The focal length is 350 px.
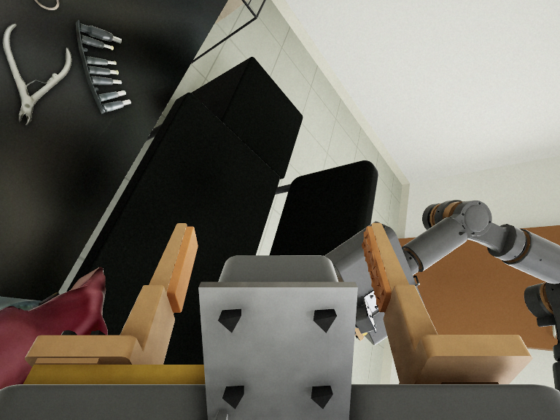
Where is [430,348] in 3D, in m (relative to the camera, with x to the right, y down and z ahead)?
(0.040, 0.037, 0.092)

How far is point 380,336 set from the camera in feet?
1.525

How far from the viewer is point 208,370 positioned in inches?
2.51

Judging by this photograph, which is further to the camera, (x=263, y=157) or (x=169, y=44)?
(x=263, y=157)

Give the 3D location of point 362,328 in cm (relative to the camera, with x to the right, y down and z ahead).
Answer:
(9.8, 14.1, 41.7)

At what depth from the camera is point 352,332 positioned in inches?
2.42

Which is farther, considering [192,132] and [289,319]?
[192,132]

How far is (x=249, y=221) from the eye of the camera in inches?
44.78

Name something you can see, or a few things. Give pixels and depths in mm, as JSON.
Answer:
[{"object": "silver cuticle nippers", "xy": [26, 100], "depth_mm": 397}]

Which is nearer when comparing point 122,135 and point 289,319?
point 289,319

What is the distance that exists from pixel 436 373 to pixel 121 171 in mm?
469

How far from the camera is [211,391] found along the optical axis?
0.213 feet

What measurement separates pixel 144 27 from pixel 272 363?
0.597 m

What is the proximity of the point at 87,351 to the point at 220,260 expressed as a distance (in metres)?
0.949

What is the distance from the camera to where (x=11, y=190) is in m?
0.380

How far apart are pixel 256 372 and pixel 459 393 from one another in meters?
0.049

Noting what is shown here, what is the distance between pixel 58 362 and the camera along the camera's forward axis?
90mm

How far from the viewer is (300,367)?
0.208ft
